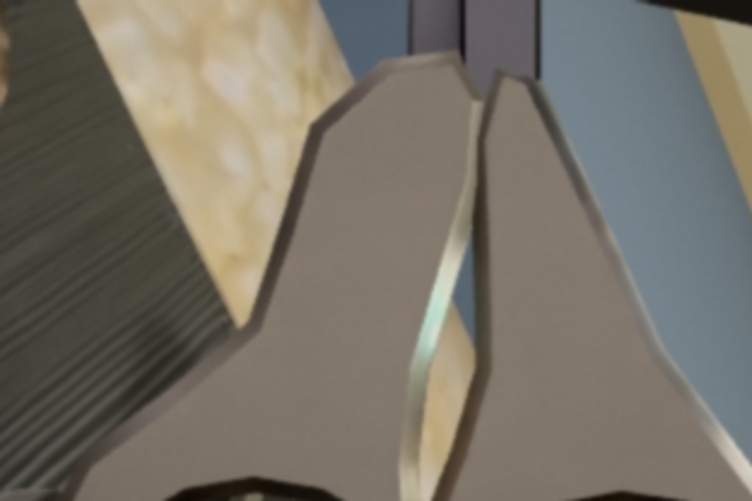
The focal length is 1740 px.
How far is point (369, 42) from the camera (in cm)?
124.6
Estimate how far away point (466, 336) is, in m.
1.313
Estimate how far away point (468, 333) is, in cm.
131.6
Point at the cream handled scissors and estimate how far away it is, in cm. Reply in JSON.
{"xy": [321, 393], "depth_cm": 9.9}
